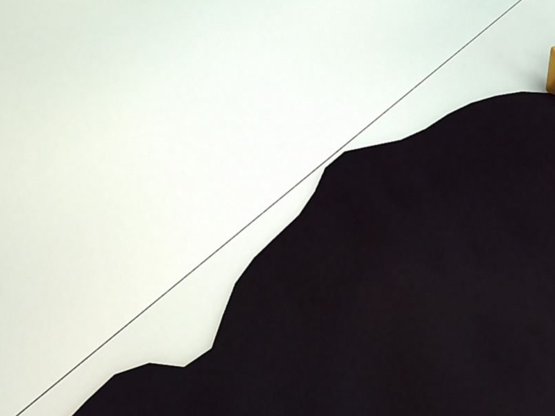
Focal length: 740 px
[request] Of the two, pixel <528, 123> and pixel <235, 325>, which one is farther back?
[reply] pixel <528, 123>
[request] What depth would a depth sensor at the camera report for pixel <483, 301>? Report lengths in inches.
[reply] 11.9
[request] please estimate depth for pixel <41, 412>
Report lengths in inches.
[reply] 11.7
